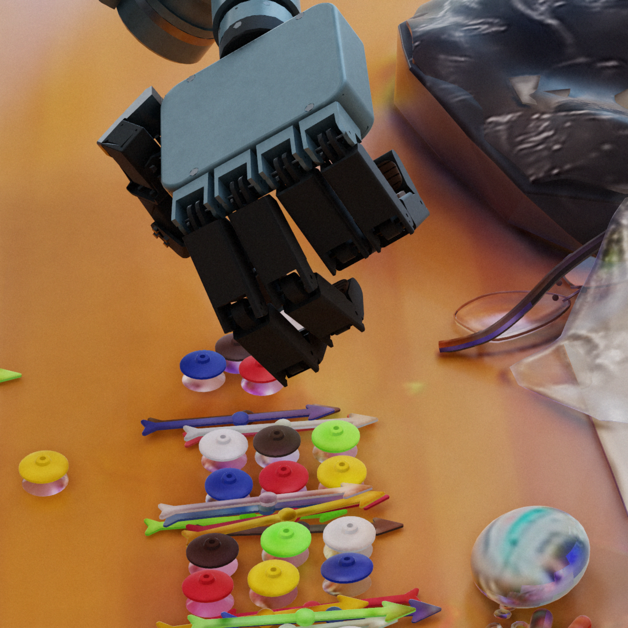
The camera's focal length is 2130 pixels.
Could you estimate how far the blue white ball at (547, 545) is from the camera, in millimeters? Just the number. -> 966
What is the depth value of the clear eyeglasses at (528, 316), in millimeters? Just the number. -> 1162
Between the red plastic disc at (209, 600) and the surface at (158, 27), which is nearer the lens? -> red plastic disc at (209, 600)
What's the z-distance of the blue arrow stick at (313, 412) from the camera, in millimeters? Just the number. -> 1093
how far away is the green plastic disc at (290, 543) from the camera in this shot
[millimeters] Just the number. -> 997
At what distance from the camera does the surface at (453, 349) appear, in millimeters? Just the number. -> 1141
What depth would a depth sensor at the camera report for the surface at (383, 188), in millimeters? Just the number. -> 1017
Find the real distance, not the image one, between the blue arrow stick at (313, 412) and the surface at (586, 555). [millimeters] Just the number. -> 184
